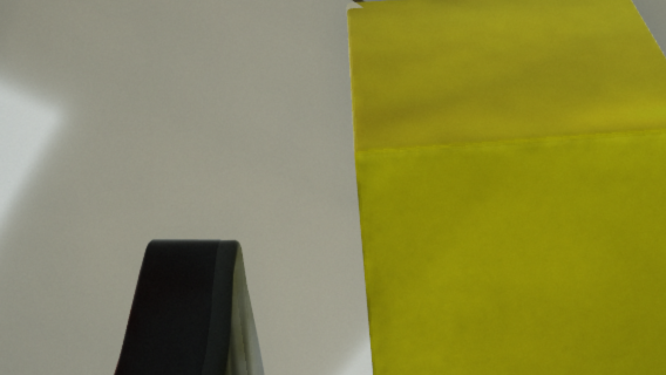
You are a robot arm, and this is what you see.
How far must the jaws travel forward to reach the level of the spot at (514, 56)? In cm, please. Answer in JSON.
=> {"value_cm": 1.0}
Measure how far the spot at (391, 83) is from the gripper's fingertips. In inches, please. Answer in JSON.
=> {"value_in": 0.9}
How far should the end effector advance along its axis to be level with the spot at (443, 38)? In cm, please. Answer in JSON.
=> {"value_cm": 1.3}
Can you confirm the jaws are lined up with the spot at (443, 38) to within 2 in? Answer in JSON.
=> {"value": true}
